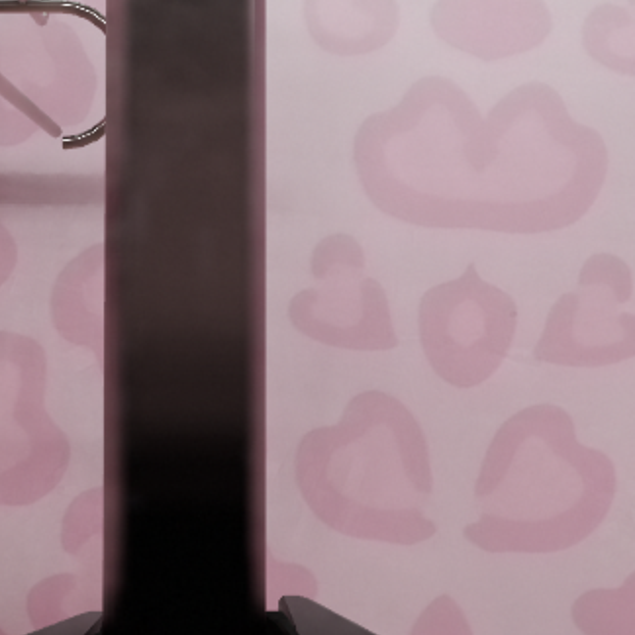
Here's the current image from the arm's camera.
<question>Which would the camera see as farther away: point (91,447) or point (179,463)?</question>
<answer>The farther one is point (91,447).</answer>
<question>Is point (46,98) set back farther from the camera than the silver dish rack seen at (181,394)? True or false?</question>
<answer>True.</answer>
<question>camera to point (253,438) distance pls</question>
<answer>Maybe 6.7 cm.</answer>
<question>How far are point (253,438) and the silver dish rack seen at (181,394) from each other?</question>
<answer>Roughly 0.6 cm.</answer>
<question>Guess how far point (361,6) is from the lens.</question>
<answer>I'd say 39.2 cm.</answer>
